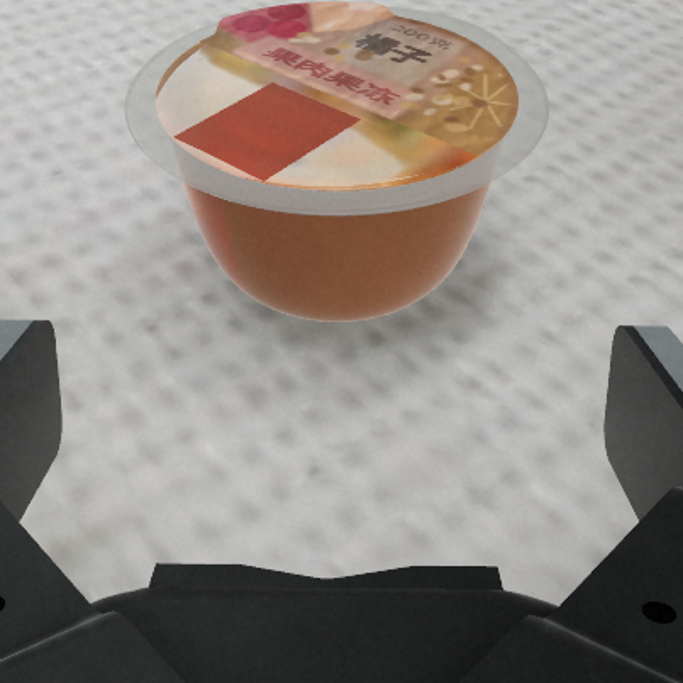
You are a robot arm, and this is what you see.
What depth would a depth sensor at the camera report for the point at (331, 605)? A rough figure will do. Answer in a sentence.
The point at (331, 605) appears at a camera distance of 8 cm.
Find the distance between the point at (297, 590) and the point at (648, 422). A rough figure will do. Answer in a sentence.
The distance separating the point at (297, 590) and the point at (648, 422) is roughly 6 cm.
Which would the camera see as farther away: the point at (648, 422) or the point at (321, 82)? Answer in a sentence.
Of the point at (648, 422) and the point at (321, 82), the one with the larger depth is the point at (321, 82).
The point at (297, 590) is how far from the camera? A rough figure will do. Answer in a sentence.
Relative to the camera, the point at (297, 590) sits at a depth of 9 cm.
Depth of the point at (510, 121) from the viewer? A rough figure will do. Tell me briefly.
The point at (510, 121) sits 19 cm from the camera.
